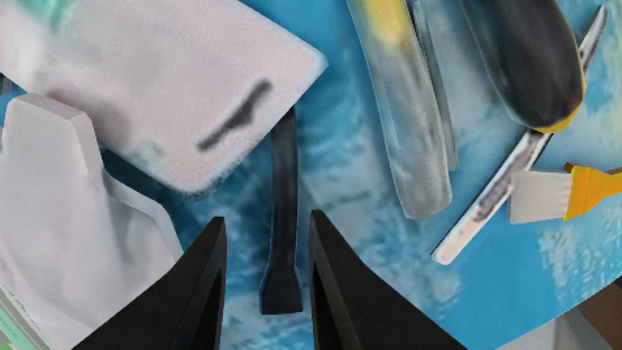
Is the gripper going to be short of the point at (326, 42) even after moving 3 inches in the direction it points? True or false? false
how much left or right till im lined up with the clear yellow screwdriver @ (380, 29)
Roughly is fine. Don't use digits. right by one inch
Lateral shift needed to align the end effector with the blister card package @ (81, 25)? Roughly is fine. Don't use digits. left by two inches
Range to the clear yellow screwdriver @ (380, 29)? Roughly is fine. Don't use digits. four inches
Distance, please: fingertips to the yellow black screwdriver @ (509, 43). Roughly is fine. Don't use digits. three inches
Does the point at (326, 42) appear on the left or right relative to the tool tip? right
